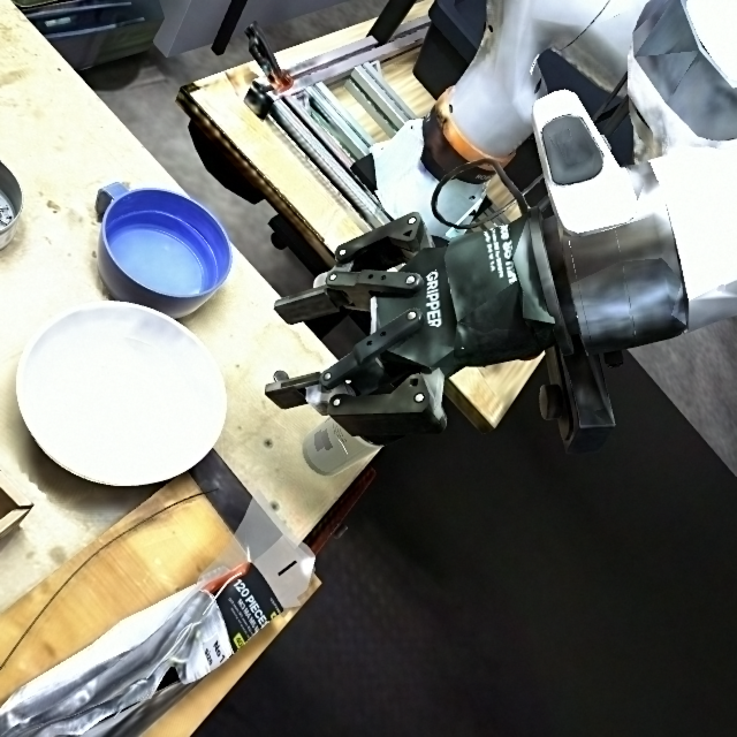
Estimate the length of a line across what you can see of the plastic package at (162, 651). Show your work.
True span ≈ 6.2 cm
Edges: (132, 615), (193, 688)
Span in the image = sqrt((193 - 132)^2 + (688 - 615)^2) = 95 px
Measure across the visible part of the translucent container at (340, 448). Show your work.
True span ≈ 4.5 cm
Edges: (323, 420), (351, 465)
Span in the image = sqrt((351 - 323)^2 + (465 - 420)^2) = 53 px
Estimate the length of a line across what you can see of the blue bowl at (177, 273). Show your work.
True span ≈ 10.9 cm
Edges: (99, 231), (229, 272)
Span in the image = sqrt((229 - 99)^2 + (272 - 231)^2) = 136 px
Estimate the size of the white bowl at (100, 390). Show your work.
True span ≈ 14.3 cm
Edges: (16, 393), (225, 393)
Span in the image = 225 - 16 = 209 px
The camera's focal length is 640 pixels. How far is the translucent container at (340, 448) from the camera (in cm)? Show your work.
Distance from the camera = focal length * true span / span in the image = 640 * 4.5 / 53 = 54.3 cm
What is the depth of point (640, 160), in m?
0.38
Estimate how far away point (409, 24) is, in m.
1.14
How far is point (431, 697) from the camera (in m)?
1.56
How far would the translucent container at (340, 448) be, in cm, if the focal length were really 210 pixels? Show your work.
Distance from the camera = focal length * true span / span in the image = 210 * 4.5 / 53 = 17.8 cm
